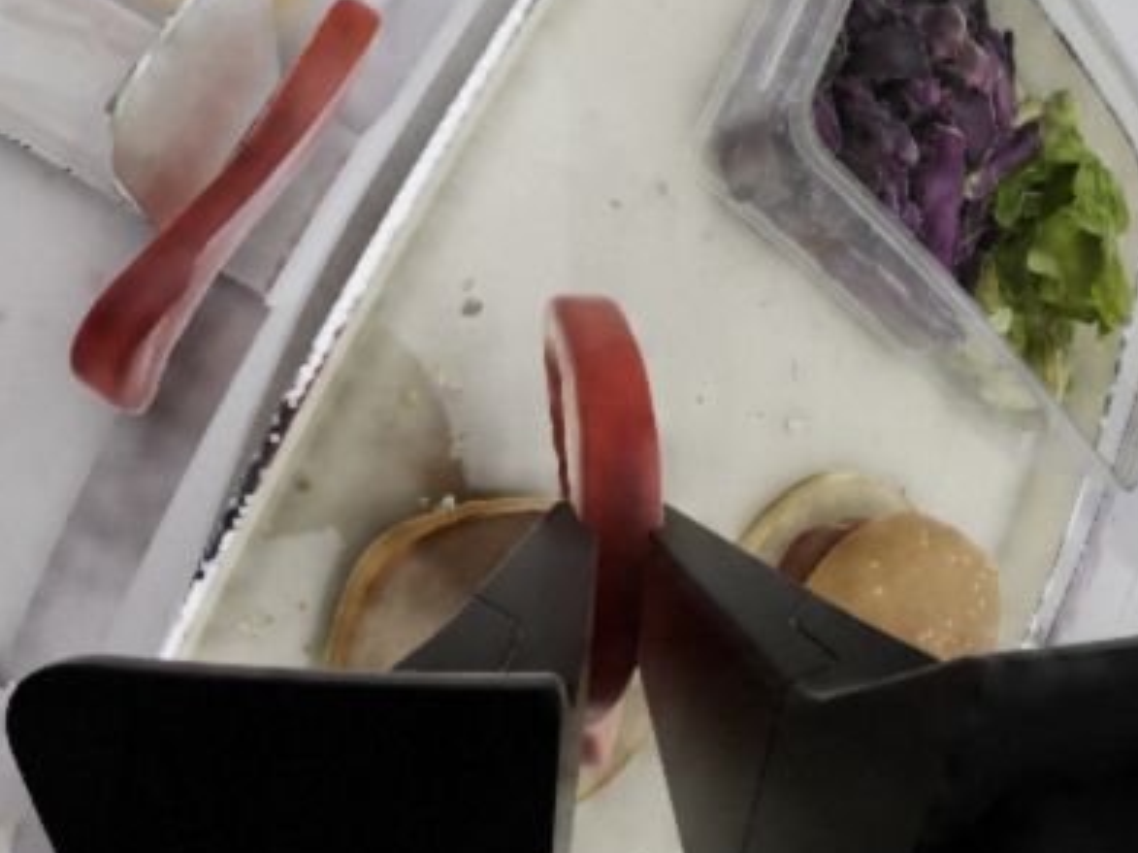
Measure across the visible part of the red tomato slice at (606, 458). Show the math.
Real size ≈ 5.2 cm
Opposite edges: (592, 294), (627, 686)
Apparent size = √((627 - 592)² + (686 - 294)²) = 394 px
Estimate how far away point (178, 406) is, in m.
0.17
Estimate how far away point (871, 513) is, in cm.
23.6
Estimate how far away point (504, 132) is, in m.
0.19
